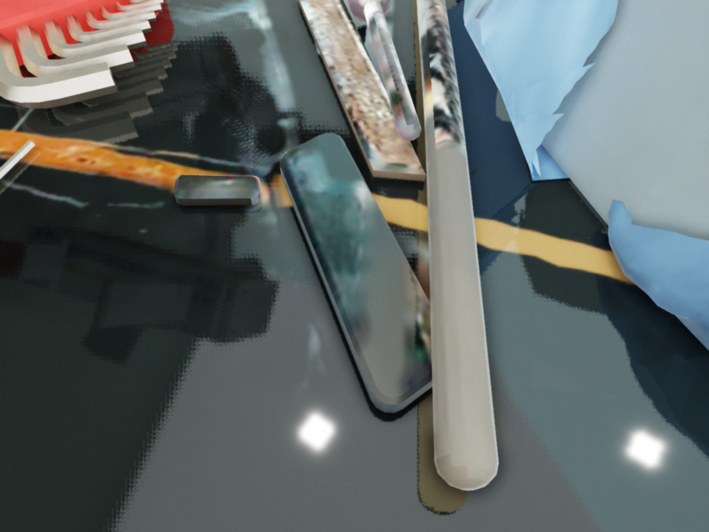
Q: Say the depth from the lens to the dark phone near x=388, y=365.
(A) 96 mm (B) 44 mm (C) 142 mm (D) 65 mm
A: (C) 142 mm
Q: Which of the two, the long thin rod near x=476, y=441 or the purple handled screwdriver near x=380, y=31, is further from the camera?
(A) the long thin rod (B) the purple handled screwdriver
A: (B) the purple handled screwdriver
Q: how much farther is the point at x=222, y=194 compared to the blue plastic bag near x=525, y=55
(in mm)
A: 31 mm
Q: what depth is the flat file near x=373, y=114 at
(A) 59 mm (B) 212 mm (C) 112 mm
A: (B) 212 mm
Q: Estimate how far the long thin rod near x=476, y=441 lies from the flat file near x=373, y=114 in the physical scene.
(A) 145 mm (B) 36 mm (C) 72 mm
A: (A) 145 mm
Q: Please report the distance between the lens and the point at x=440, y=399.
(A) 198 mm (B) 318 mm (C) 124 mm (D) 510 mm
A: (C) 124 mm
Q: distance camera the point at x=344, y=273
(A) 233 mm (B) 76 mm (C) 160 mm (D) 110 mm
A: (C) 160 mm
